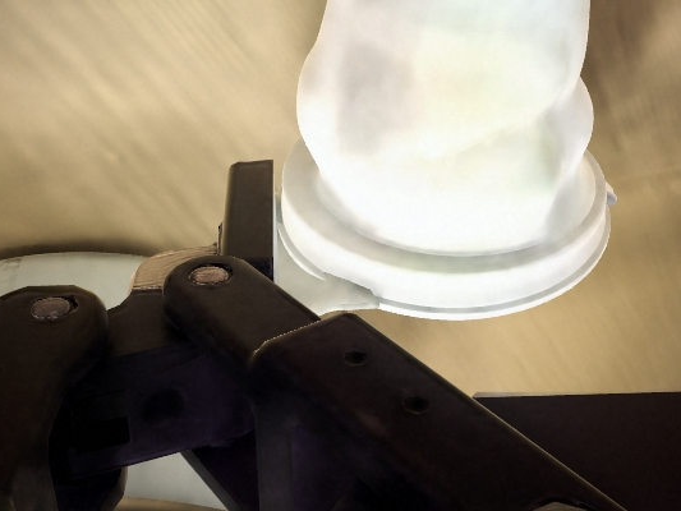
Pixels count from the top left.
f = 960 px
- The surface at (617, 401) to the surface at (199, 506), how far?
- roughly 16.2 cm
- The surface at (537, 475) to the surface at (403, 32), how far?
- roughly 10.7 cm
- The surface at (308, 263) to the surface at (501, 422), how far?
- roughly 12.2 cm
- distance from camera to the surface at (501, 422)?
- roughly 8.4 cm
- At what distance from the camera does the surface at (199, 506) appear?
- roughly 23.9 cm
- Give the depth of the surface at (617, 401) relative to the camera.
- roughly 9.7 cm
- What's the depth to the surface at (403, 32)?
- roughly 16.9 cm
